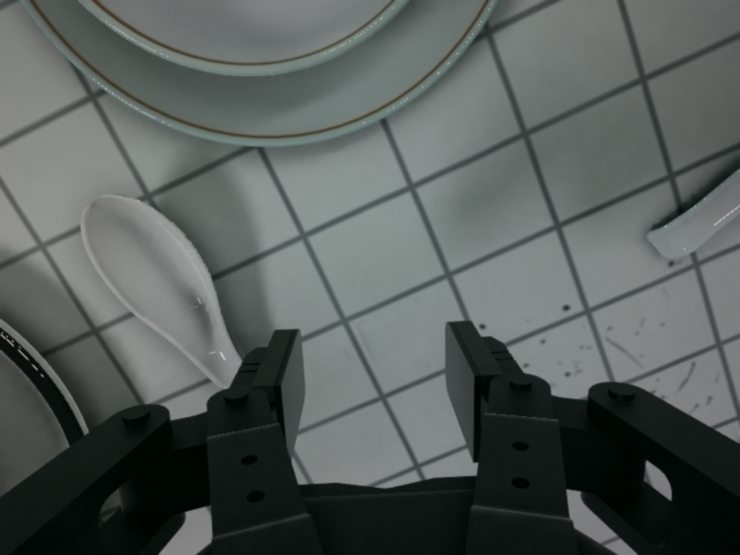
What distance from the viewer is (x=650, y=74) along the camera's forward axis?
0.21m

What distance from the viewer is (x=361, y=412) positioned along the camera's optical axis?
244 mm

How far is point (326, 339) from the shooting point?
0.767 ft

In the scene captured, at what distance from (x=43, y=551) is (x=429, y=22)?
18.0 cm

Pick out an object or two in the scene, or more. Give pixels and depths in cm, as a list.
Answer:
- plain pale spoon (687, 225): 21.5 cm

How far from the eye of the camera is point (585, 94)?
209 millimetres

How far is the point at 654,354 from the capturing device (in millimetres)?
241

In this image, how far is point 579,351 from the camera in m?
0.24

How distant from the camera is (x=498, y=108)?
21.0 cm

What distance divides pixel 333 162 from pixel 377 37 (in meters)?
0.05

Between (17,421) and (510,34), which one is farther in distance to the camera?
(17,421)

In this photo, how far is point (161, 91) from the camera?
19.0 cm

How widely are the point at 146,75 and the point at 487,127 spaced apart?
0.404ft

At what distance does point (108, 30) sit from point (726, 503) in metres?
0.21

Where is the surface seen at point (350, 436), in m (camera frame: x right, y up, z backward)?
(-0.009, -0.071, -0.247)

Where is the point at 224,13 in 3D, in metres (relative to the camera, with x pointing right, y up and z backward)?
(-0.046, 0.085, -0.178)

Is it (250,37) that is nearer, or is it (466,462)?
(250,37)

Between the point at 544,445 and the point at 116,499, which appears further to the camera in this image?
the point at 116,499
